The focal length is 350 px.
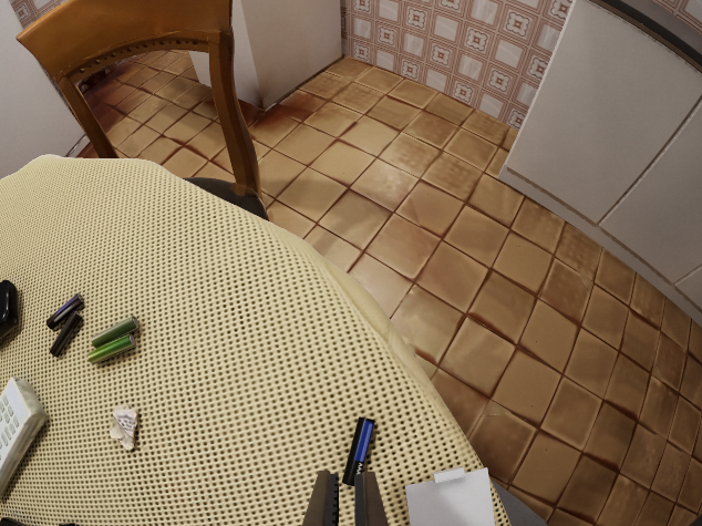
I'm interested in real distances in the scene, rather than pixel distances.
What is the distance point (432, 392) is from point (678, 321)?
159.2cm

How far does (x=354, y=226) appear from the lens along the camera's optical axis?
1.233 meters

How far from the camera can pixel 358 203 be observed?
1.278 m

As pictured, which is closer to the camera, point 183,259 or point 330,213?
point 183,259

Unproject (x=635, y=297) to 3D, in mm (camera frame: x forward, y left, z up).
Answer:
(1090, -1149, -139)

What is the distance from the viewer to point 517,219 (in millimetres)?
1247

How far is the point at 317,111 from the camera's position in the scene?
1522mm

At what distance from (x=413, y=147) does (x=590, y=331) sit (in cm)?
101.4

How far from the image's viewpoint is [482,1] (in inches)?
42.63

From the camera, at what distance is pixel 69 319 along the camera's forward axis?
8.66 inches

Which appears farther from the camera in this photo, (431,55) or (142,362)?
(431,55)

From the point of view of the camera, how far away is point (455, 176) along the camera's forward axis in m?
1.339

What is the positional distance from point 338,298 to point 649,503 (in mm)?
1464

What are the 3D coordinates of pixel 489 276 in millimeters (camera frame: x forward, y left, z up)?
(1142, -478, -46)

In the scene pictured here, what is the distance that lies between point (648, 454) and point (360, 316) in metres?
1.386

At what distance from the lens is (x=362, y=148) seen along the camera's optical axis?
1.405m

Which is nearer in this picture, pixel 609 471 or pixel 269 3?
pixel 609 471

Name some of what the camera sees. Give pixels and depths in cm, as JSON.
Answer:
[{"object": "green battery", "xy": [110, 348], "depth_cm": 21.1}, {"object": "black blue battery", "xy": [359, 452], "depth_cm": 18.6}, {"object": "crumpled white paper scrap", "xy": [125, 432], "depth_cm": 18.9}]
